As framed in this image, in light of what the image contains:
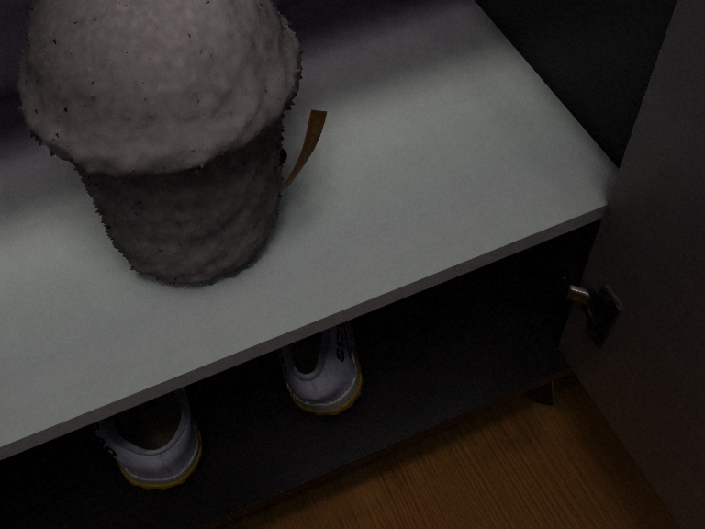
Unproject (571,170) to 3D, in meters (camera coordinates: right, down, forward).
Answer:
(0.139, -0.060, 0.450)

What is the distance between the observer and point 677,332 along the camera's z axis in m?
0.413

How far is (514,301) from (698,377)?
225mm

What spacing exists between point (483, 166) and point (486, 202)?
0.096 feet

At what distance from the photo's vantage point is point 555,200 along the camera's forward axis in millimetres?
438

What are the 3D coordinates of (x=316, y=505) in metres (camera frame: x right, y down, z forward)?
(-0.034, 0.227, 0.669)

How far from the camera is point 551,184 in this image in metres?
0.445

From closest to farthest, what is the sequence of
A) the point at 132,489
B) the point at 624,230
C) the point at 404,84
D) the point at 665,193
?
1. the point at 665,193
2. the point at 624,230
3. the point at 404,84
4. the point at 132,489

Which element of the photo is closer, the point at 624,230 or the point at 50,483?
the point at 624,230

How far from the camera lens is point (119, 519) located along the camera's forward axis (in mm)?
549

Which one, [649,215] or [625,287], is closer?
[649,215]

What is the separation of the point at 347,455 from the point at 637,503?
0.283 meters

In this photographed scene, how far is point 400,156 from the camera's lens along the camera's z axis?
1.536 feet

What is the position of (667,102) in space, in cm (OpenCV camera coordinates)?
(15.3, -7.8, 34.3)

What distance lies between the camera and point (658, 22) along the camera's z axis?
0.363 m

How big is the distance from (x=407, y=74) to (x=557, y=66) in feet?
0.344

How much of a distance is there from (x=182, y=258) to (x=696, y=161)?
0.883ft

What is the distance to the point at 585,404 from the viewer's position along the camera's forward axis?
0.700 meters

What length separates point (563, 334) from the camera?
1.866ft

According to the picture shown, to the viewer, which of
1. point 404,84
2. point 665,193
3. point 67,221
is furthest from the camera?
point 404,84

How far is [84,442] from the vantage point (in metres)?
0.586

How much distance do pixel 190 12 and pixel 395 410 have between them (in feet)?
1.220

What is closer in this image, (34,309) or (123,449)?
(34,309)
